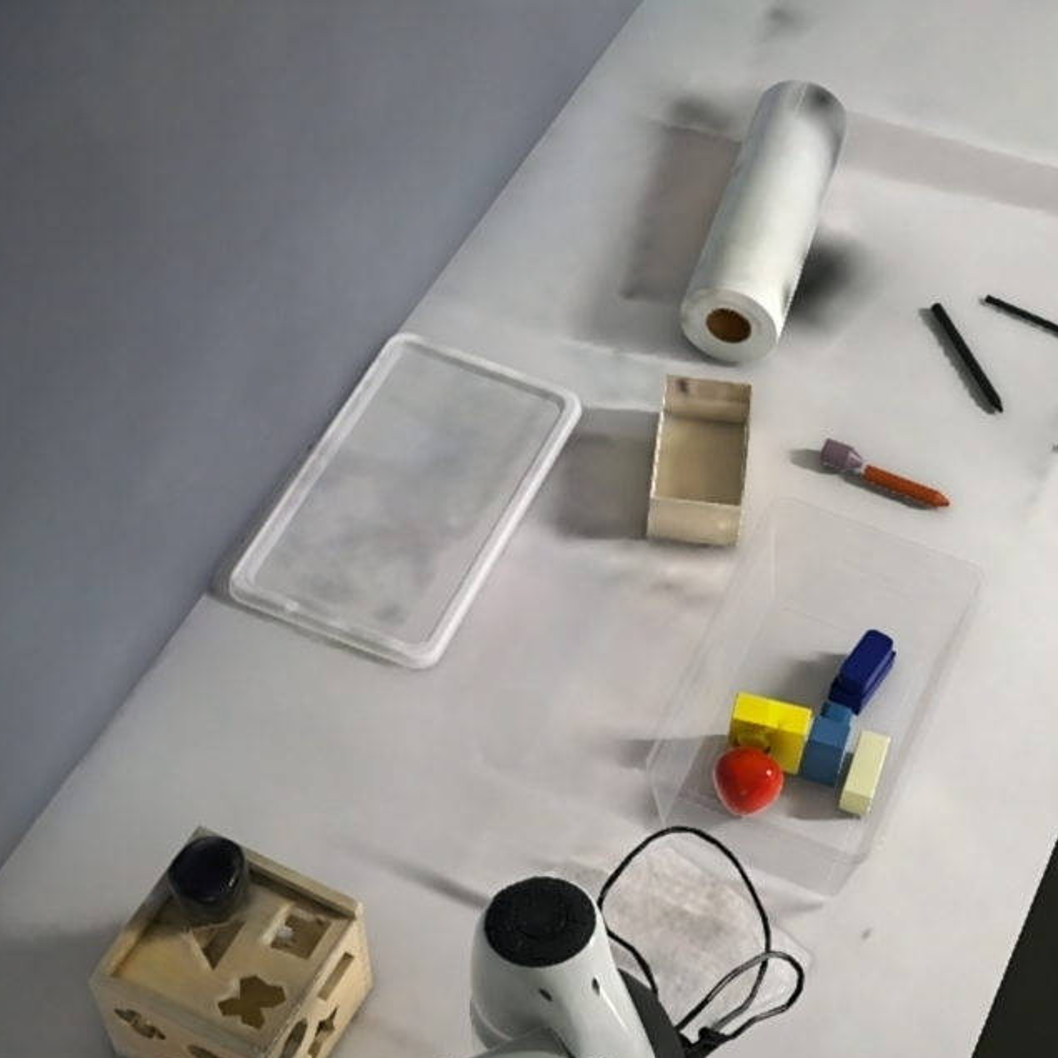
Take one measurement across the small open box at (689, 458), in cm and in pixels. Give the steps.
Physical span ≈ 8.6 cm
Edges: (655, 454), (746, 465)
Span in the image = sqrt((746 - 655)^2 + (465 - 454)^2) = 92 px
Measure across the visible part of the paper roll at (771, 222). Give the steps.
Physical span ≈ 9.7 cm
Edges: (719, 205), (812, 236)
Span in the image = sqrt((812 - 719)^2 + (236 - 205)^2) = 98 px
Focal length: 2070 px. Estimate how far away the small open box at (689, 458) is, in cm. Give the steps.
Depth = focal length * physical span / span in the image = 2070 * 8.6 / 92 = 193.5 cm
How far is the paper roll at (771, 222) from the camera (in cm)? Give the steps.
Depth = focal length * physical span / span in the image = 2070 * 9.7 / 98 = 204.9 cm
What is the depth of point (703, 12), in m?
2.316
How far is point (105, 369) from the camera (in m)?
1.501
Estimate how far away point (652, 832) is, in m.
1.723
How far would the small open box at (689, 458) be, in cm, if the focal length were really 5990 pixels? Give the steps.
Depth = focal length * physical span / span in the image = 5990 * 8.6 / 92 = 559.9 cm
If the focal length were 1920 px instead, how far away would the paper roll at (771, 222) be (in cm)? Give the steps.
Depth = focal length * physical span / span in the image = 1920 * 9.7 / 98 = 190.0 cm
